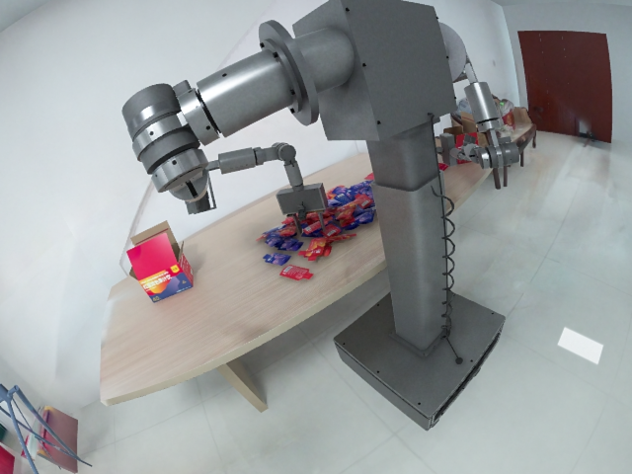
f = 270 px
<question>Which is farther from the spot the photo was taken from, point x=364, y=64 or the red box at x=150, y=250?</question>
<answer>the red box at x=150, y=250</answer>
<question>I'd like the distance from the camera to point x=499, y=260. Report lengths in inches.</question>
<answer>65.3 inches</answer>
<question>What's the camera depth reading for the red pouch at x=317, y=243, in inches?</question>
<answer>41.1 inches</answer>
